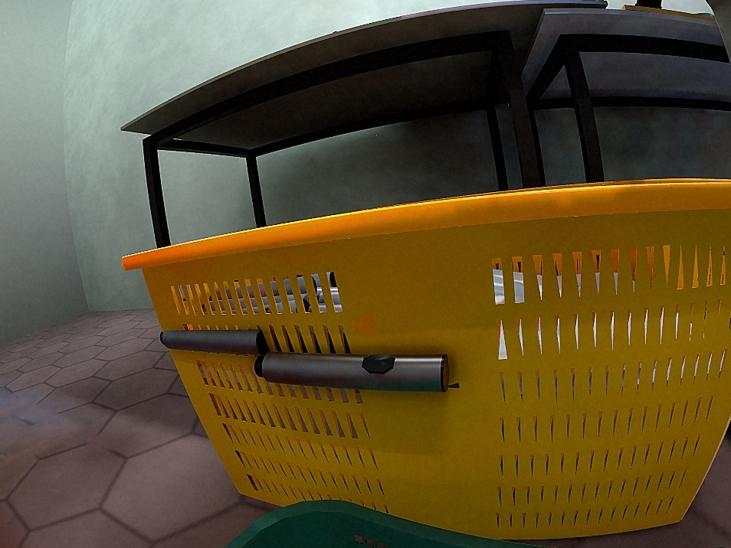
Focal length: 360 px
Operator: What's the depth of the yellow crate at pixel (385, 294) in this frame? Tell me briefly.
Robot: I'd say 23.3 cm.
Operator: Say the depth of the surface at (709, 377). Tell me briefly.
Robot: The depth is 16.5 cm.
Operator: Along the optical axis, what's the offset from the surface at (441, 232) to the grey metal cylinder at pixel (241, 344)? Tell me briefly.
Robot: Approximately 7.3 cm.
